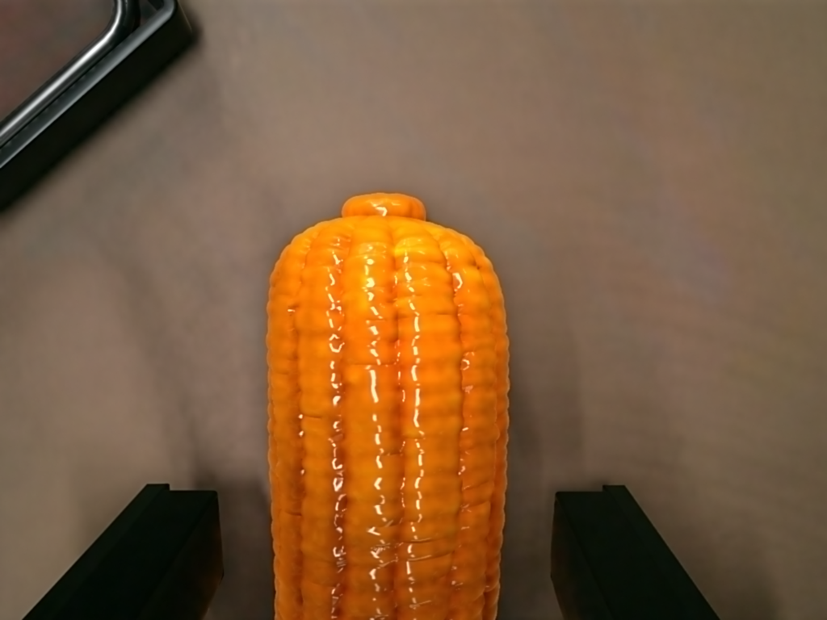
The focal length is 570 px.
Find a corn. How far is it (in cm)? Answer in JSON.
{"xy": [402, 490], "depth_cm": 9.1}
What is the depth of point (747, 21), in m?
0.14
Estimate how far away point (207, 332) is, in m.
0.14
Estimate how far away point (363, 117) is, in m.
0.14
